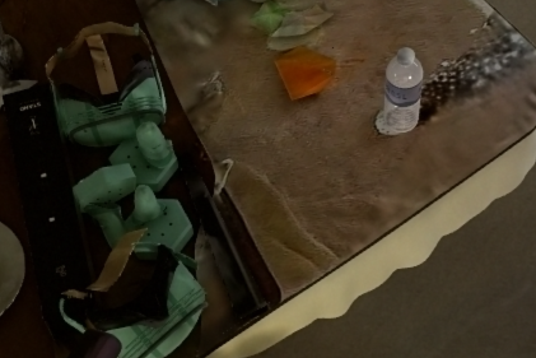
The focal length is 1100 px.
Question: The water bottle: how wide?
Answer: around 6 cm

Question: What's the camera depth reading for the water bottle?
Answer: around 182 cm

